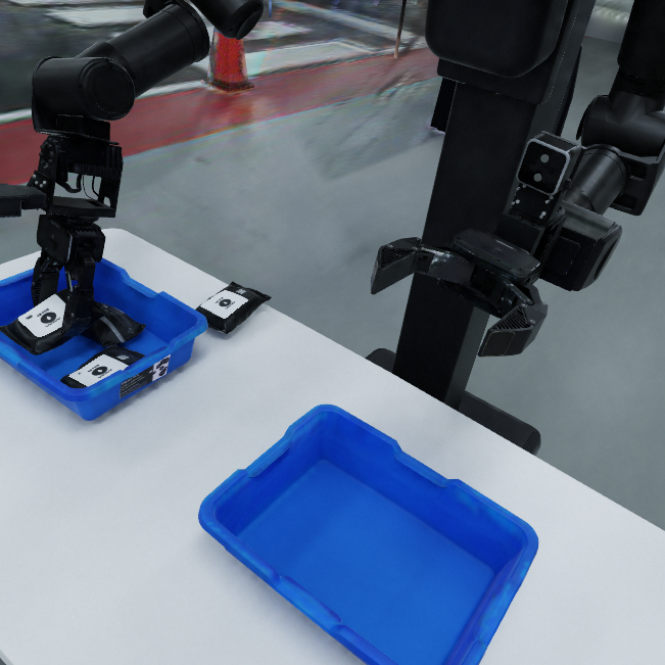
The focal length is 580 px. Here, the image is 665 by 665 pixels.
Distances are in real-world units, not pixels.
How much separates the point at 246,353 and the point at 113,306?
9.75 inches

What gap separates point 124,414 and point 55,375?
0.133 metres

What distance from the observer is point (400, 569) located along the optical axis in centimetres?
67.0

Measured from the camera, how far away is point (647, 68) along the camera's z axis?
757 millimetres

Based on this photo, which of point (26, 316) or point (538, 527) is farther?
point (26, 316)

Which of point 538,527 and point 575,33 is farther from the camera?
point 575,33

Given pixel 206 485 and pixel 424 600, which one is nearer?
pixel 424 600

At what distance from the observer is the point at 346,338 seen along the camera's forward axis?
7.504 feet

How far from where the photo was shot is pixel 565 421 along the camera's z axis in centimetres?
203.6

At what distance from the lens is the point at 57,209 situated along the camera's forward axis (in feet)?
2.568

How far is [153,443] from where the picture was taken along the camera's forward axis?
2.592 ft

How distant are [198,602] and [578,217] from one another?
603 millimetres

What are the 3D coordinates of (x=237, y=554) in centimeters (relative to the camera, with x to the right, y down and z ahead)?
(-9.6, 22.6, 58.8)

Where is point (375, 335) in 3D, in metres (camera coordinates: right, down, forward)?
(0.173, 0.017, 2.324)

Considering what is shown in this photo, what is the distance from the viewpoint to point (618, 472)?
1.864 m

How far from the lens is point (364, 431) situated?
74.3 cm

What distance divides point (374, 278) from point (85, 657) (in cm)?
46.1
